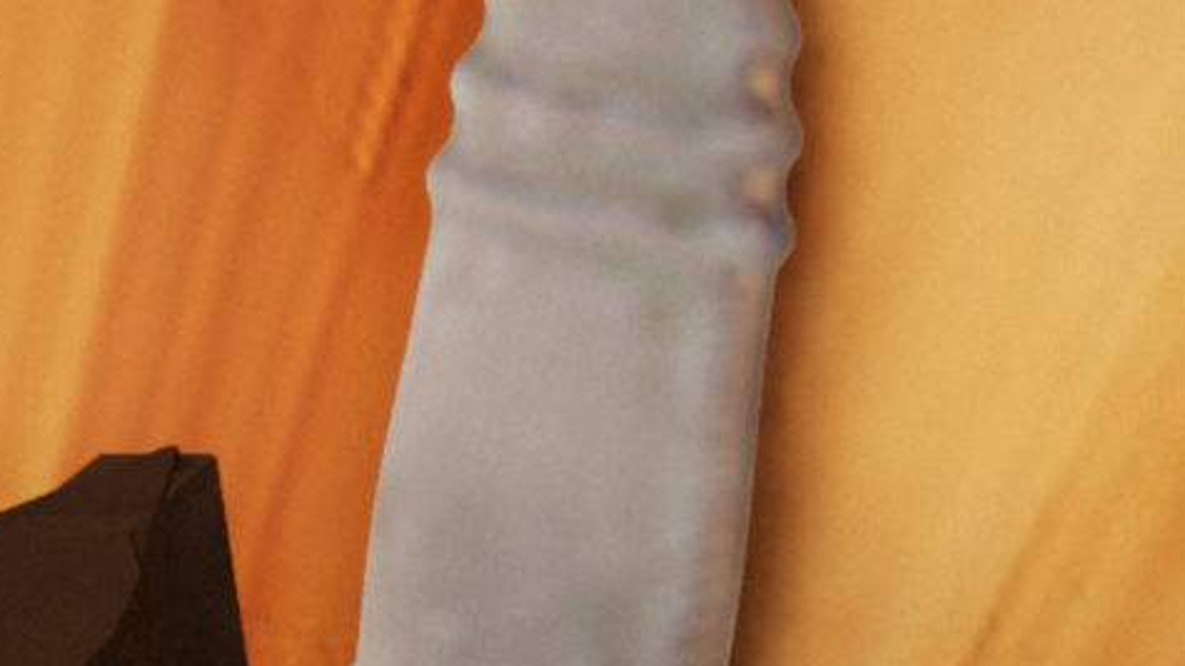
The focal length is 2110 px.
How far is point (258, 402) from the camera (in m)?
0.13
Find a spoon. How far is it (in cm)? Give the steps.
Pixel: (560, 233)
Edges: (401, 368), (758, 414)
Apparent size = √((758 - 401)² + (414 - 368)²) = 360 px
Actual size ≈ 1.9 cm
Distance = focal length · actual size / apparent size = 2110 · 1.9 / 360 = 11.1 cm
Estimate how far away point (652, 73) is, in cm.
10.7
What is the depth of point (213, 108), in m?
0.12
